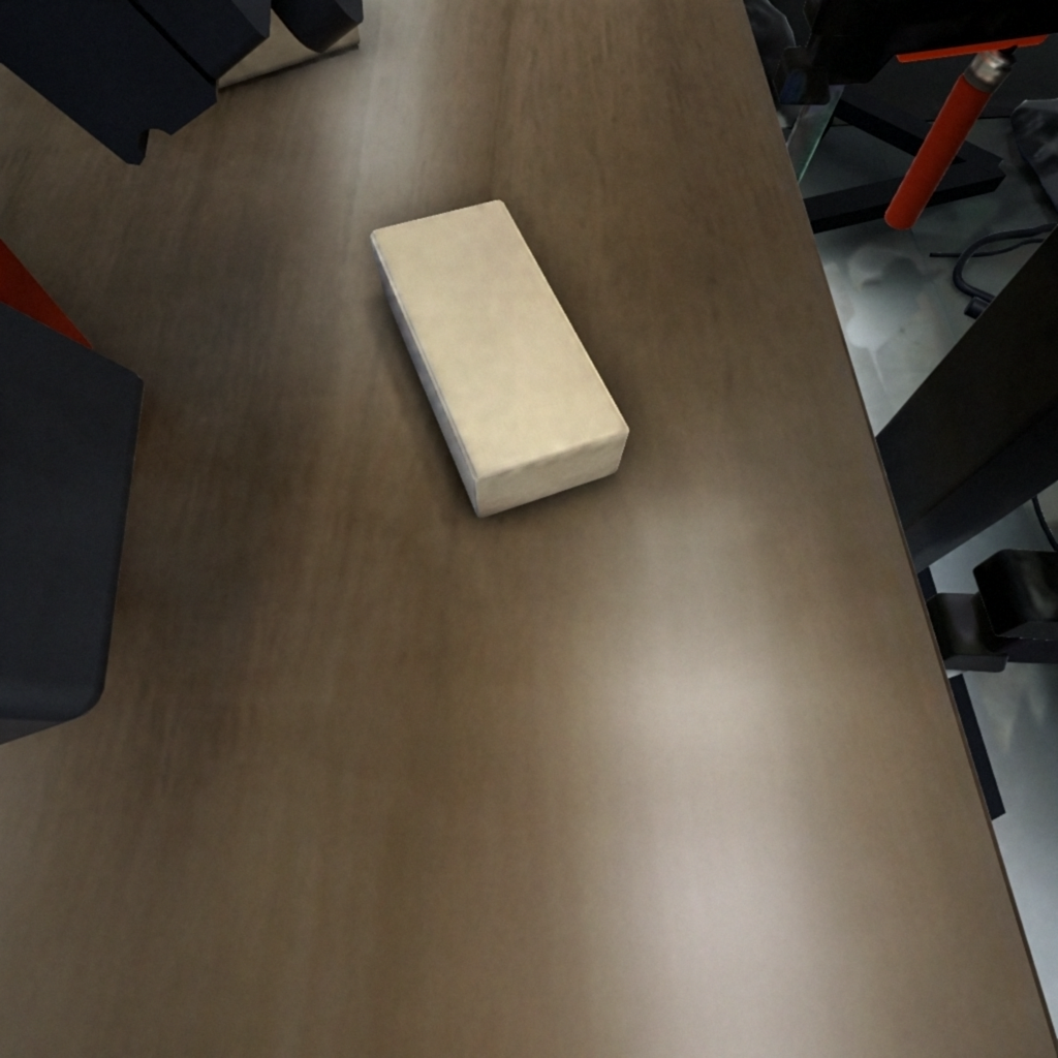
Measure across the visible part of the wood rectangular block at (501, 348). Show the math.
Actual size ≈ 2.9 cm
Endpoints: (421, 382), (569, 320)
Size in pixels = √((569 − 421)² + (382 − 320)²) = 160 px
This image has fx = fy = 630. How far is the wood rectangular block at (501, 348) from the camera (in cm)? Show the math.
Depth = focal length × actual size ÷ size in pixels = 630 × 2.9 ÷ 160 = 11.4 cm
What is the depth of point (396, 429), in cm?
12.2
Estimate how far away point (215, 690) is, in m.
0.10
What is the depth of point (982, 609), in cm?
17.7
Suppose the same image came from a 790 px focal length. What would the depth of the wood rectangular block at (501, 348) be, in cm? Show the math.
Depth = focal length × actual size ÷ size in pixels = 790 × 2.9 ÷ 160 = 14.3 cm
